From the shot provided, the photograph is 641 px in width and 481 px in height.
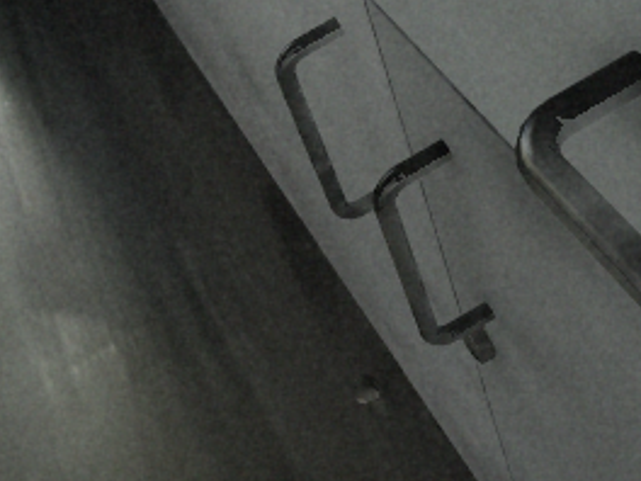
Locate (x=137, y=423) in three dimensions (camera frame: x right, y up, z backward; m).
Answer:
(-0.184, -0.183, -1.064)

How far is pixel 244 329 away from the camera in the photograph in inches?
43.22

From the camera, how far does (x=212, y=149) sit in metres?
1.264

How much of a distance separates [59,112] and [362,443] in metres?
0.651

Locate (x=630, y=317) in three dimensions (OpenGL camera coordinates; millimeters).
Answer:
(79, -19, -277)

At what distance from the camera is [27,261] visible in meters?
1.237

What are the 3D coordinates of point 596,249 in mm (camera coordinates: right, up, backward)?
(44, -1, -173)

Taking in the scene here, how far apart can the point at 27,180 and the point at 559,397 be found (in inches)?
40.57

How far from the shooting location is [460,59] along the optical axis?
0.290 m

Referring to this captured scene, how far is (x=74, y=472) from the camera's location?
1049mm

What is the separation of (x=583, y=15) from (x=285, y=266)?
93.4cm

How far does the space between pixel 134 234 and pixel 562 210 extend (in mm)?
1069

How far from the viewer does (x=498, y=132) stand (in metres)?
0.294

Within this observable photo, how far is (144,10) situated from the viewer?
146.0 cm

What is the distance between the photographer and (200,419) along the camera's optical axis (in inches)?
41.24

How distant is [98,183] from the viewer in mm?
1283

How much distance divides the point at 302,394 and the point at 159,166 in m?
0.379
